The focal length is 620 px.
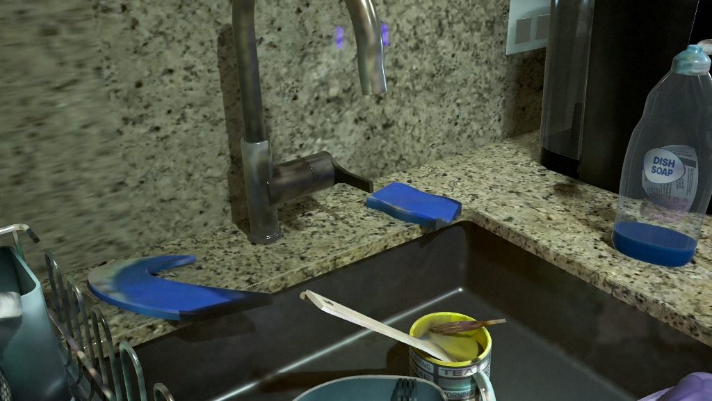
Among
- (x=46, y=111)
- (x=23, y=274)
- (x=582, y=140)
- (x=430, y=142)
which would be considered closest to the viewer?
(x=23, y=274)

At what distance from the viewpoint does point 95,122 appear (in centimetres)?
65.6

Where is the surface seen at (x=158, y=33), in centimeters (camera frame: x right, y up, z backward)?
(-21.2, 17.9, -66.1)

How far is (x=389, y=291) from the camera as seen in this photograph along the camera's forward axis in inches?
31.95

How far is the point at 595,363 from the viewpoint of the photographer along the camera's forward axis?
72.7 cm

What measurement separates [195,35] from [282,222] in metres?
0.253

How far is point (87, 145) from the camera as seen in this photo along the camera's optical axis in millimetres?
659

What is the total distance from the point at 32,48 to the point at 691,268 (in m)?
0.725

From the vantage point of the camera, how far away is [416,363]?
0.677 meters

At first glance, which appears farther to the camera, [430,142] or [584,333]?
[430,142]

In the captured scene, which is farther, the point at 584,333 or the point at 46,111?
the point at 584,333

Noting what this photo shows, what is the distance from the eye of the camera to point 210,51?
27.58 inches

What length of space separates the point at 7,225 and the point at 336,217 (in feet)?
1.233

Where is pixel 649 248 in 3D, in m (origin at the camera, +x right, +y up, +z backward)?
(0.326, -0.053, -0.684)

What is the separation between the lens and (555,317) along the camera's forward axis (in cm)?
76.2

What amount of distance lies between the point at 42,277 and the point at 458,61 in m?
0.631

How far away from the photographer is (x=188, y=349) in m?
0.659
